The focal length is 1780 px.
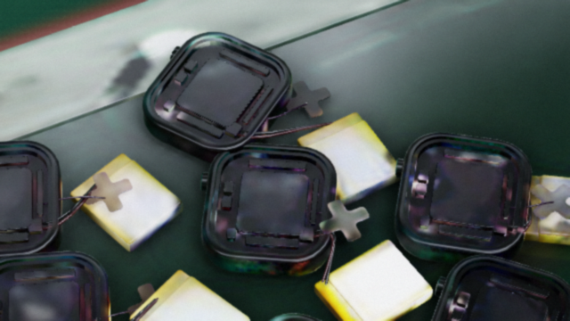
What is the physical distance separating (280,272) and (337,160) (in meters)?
0.046

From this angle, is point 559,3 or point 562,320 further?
point 559,3

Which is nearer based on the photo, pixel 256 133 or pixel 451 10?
pixel 256 133

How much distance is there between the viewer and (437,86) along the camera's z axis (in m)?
0.608

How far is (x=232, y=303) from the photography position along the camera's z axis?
0.556 meters

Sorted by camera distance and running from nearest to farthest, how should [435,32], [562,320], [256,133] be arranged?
[562,320] < [256,133] < [435,32]

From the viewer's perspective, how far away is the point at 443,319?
1.778 feet

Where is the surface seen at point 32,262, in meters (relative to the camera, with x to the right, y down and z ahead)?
(-0.079, 0.032, 0.554)

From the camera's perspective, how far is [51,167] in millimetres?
575

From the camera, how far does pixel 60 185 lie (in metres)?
0.571

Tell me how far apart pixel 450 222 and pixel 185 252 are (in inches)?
3.33

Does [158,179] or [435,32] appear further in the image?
[435,32]

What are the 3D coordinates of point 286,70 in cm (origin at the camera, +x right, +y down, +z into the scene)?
(0.0, -3.0, 59.7)

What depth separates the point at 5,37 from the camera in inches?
24.64

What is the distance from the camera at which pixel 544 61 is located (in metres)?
0.615

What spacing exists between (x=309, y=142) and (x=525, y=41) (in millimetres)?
90

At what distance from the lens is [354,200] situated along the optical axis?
0.577 meters

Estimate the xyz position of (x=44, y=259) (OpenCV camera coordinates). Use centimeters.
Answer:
(-7.5, 3.1, 55.4)

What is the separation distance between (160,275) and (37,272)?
39 millimetres

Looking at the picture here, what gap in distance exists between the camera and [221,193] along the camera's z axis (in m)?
0.572

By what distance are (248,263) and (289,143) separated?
0.183ft

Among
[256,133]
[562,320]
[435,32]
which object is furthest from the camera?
[435,32]
